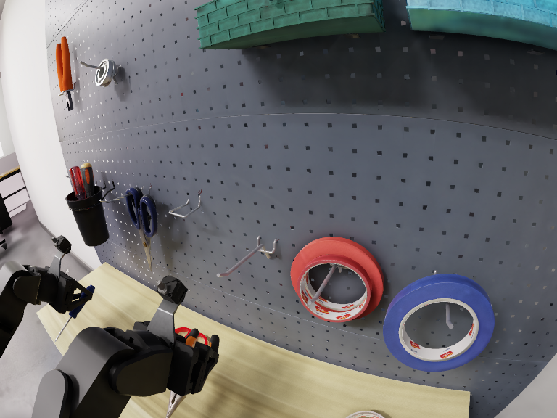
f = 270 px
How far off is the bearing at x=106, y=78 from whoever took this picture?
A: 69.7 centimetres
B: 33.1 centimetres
B: 33.1 centimetres

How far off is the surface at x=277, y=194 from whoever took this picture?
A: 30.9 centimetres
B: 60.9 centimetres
A: 30.9 centimetres

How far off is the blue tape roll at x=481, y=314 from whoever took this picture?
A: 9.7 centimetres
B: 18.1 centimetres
B: 18.1 centimetres

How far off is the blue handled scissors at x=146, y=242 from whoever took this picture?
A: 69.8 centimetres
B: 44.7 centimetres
B: 44.7 centimetres

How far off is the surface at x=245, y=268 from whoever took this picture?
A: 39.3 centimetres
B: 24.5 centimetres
A: 39.3 centimetres

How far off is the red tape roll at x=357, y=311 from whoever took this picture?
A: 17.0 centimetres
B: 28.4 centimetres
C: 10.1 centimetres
B: 28.4 centimetres

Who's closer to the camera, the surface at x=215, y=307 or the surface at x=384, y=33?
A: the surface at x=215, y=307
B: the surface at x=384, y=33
B: the surface at x=384, y=33

